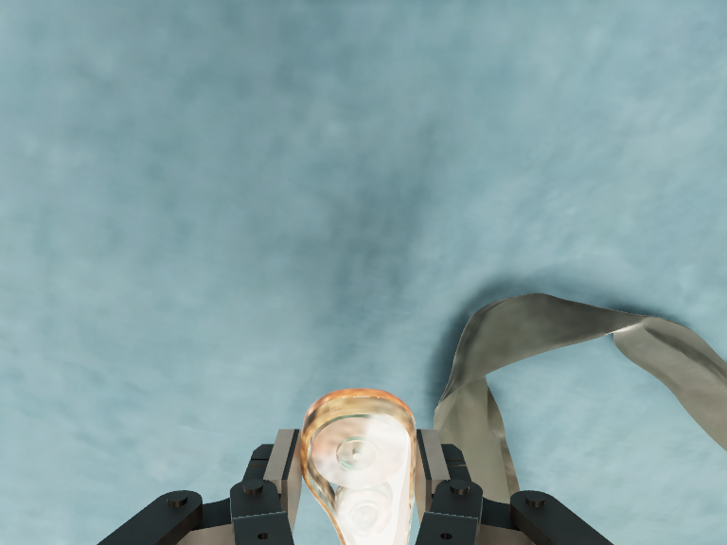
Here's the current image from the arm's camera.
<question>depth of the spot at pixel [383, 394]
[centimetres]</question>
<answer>21.2 centimetres.</answer>
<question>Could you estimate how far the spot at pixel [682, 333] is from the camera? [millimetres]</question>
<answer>266 millimetres.</answer>
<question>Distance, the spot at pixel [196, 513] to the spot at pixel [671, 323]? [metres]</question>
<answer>0.190 metres.</answer>
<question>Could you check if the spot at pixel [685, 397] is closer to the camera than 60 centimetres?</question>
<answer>Yes.</answer>
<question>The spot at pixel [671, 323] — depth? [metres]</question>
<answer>0.262 metres.</answer>
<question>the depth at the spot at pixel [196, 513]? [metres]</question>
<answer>0.166 metres.</answer>
